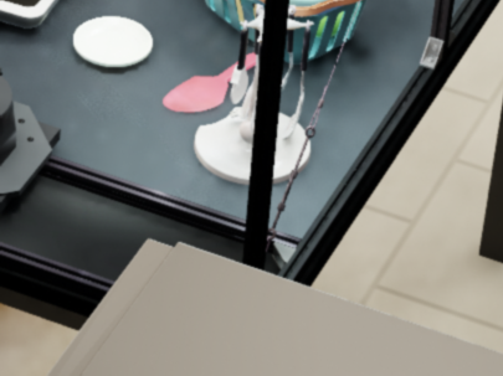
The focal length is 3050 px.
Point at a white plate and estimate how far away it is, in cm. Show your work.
Location: (132, 45)
Edge pixels: (73, 41), (152, 41)
Size in the image = 152 - 73 = 79 px
Real size ≈ 9.8 cm
Distance from the camera = focal length · real size / size in the image = 3050 · 9.8 / 79 = 378.4 cm
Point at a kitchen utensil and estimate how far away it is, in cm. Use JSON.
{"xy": [235, 96], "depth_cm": 360.6}
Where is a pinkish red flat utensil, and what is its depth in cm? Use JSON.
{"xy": [194, 87], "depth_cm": 375.5}
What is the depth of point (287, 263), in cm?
349.3
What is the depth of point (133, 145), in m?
3.66
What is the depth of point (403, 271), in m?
4.69
